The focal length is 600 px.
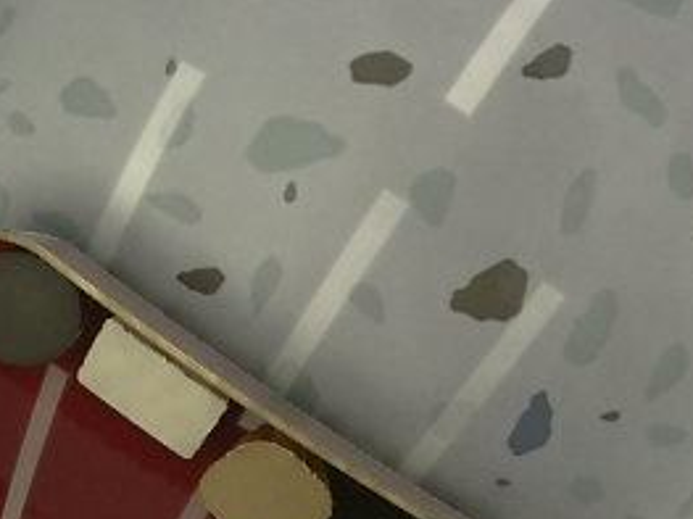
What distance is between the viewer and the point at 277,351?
0.480ft

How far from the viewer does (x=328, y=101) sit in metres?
0.132

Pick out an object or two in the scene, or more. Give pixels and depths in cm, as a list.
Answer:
- tan chocolate (280, 501): 12.9 cm

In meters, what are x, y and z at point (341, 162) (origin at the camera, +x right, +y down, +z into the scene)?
(-0.001, -0.022, 0.135)

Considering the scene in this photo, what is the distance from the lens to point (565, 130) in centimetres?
12.8

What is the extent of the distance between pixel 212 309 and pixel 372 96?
0.210 ft

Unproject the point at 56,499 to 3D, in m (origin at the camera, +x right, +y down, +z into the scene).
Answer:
(-0.092, 0.071, 0.160)

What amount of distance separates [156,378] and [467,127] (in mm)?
92

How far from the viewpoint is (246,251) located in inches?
5.56

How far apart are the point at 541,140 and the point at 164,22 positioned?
0.092 metres

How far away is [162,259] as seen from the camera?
14.4cm

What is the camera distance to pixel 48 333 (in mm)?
133

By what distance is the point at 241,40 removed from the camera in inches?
5.12

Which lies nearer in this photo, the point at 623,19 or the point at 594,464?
the point at 623,19

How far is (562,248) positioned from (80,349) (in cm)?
12.5

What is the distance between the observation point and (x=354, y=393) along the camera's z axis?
147 millimetres
